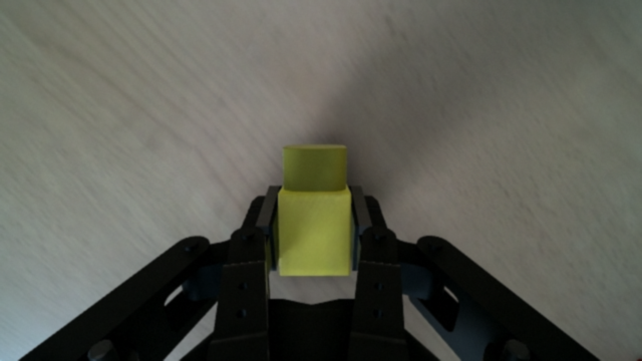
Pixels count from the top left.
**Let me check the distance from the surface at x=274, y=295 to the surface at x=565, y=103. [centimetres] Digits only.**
18.6

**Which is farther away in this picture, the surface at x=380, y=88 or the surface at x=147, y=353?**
surface at x=380, y=88

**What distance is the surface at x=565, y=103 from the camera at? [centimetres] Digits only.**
16.3

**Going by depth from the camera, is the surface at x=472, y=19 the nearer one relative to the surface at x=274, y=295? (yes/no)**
Yes

